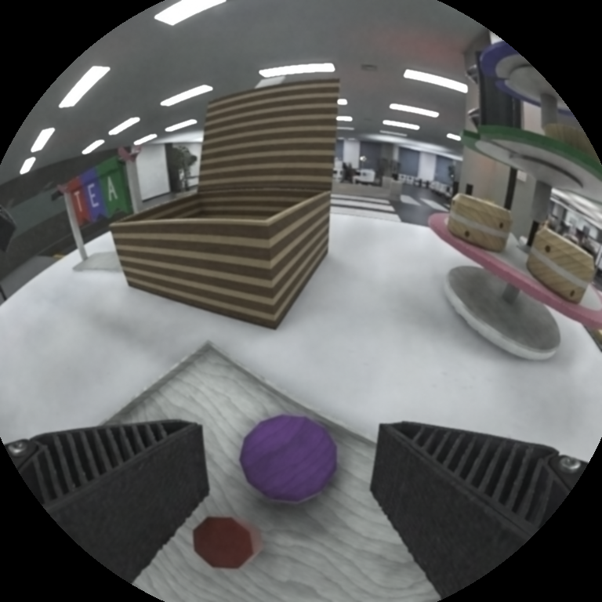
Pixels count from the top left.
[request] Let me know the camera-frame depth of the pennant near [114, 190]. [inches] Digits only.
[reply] 8.2
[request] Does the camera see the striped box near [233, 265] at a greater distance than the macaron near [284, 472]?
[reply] Yes
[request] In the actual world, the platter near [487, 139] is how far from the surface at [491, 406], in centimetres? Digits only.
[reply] 20.1
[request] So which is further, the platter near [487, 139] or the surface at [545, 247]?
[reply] platter near [487, 139]
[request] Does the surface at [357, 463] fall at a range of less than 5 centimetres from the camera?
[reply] No
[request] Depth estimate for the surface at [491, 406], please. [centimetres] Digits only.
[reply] 9.5
